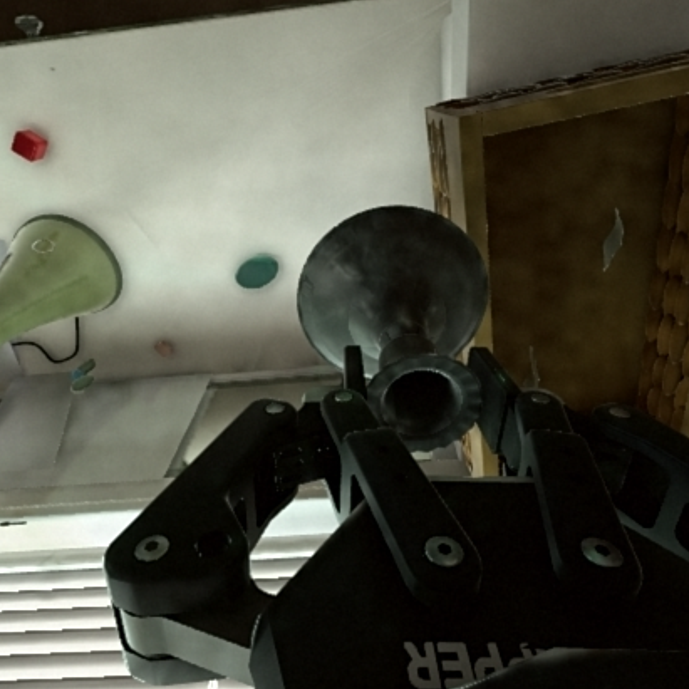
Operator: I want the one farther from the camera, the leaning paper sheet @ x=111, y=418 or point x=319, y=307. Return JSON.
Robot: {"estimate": "leaning paper sheet @ x=111, y=418"}
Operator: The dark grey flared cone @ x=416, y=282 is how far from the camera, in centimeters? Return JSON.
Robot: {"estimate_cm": 19.9}
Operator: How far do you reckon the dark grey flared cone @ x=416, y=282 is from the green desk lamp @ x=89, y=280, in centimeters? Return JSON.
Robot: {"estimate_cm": 51.5}
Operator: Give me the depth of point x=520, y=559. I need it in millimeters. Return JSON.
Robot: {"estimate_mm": 79}
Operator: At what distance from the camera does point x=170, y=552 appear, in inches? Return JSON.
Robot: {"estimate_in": 3.0}
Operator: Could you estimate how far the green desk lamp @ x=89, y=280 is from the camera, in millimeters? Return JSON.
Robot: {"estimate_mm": 571}
